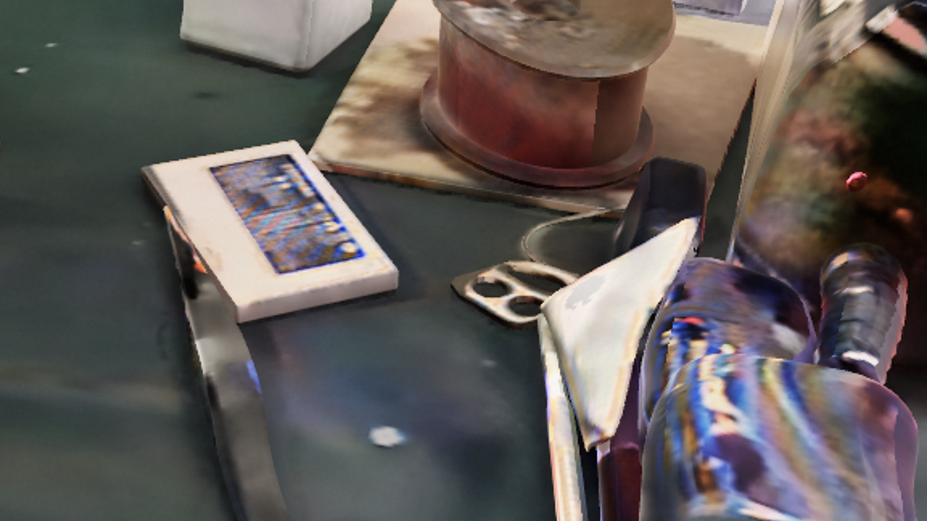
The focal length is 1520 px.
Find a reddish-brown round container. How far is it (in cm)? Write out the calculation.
Pixel: (522, 42)
Edges: (437, 54), (648, 68)
Apparent size = sqrt((648 - 437)**2 + (68 - 54)**2) = 211 px
Actual size ~ 6.4 cm
Distance = focal length * actual size / apparent size = 1520 * 6.4 / 211 = 46.1 cm
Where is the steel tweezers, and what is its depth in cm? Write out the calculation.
Pixel: (218, 383)
Edges: (201, 405), (260, 390)
Apparent size = sqrt((260 - 201)**2 + (405 - 390)**2) = 61 px
Actual size ~ 1.5 cm
Distance = focal length * actual size / apparent size = 1520 * 1.5 / 61 = 37.4 cm
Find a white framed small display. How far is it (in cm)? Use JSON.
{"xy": [243, 243], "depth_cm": 40.7}
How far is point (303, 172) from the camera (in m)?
0.438
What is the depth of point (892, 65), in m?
0.339
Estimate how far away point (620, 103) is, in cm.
43.4
